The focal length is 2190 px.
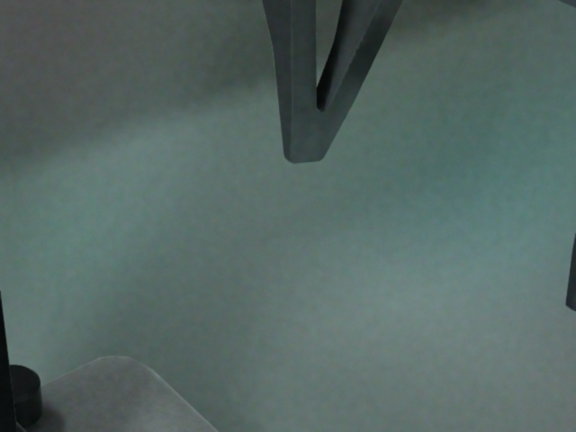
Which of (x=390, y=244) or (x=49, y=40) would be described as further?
(x=49, y=40)

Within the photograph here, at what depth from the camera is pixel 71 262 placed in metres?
1.944

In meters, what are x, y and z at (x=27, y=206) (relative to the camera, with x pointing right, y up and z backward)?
(-0.239, 0.009, -2.011)

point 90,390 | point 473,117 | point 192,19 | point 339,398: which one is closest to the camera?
point 90,390

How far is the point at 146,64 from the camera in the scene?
86.46 inches

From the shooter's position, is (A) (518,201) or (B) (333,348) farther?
(A) (518,201)

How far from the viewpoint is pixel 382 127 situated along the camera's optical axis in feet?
6.899

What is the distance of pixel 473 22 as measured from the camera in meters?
2.249

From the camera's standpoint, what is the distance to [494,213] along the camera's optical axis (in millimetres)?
1992

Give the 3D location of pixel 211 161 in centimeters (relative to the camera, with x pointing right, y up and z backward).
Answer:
(-7.2, 5.1, -206.2)

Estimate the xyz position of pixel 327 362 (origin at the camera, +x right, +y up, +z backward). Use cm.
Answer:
(3.3, -12.2, -183.2)

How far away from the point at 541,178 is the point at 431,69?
8.13 inches

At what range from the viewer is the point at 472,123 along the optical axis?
6.907ft

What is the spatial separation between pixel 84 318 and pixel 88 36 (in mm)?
449

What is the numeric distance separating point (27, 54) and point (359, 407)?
0.622m

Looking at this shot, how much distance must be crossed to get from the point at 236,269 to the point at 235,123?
22.5 centimetres

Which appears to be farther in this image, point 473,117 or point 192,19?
point 192,19

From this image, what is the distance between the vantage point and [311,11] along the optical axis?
560mm

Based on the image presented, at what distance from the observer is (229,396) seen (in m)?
1.800

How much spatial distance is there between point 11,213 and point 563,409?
0.549m

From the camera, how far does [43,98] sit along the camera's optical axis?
2.150 m

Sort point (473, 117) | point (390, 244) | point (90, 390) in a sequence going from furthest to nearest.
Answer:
point (473, 117) > point (390, 244) > point (90, 390)

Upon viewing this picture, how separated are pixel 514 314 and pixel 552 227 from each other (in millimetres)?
129
